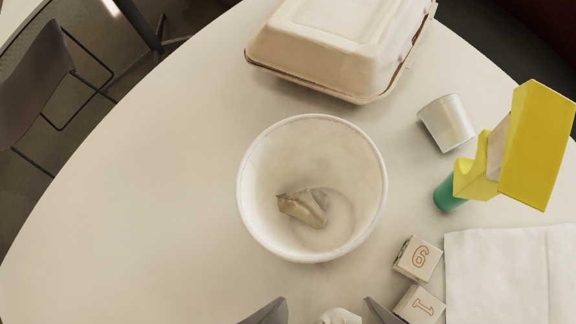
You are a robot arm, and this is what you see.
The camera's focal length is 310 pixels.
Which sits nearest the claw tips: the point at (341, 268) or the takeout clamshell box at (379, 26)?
the point at (341, 268)
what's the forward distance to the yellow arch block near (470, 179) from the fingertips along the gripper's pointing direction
approx. 0.092 m
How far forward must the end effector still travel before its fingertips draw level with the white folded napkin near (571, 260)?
approx. 0.104 m
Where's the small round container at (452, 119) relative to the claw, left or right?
right
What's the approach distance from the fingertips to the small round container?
approx. 0.186 m
